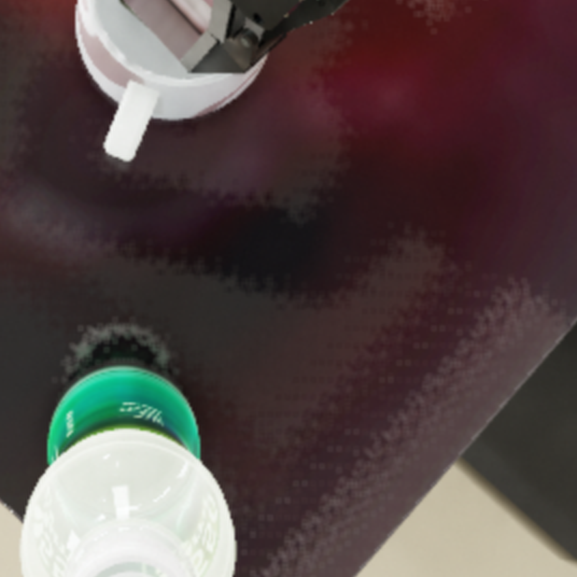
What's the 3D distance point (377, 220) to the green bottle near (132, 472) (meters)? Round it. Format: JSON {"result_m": 0.23}
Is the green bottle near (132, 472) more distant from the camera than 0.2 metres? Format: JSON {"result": true}
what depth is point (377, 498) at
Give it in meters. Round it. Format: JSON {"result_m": 0.53}
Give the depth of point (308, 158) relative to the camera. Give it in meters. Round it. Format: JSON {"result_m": 0.51}
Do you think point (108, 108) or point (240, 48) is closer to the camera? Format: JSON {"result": "point (240, 48)"}
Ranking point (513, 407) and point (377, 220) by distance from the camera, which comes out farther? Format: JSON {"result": "point (513, 407)"}
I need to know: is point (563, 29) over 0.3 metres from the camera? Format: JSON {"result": true}
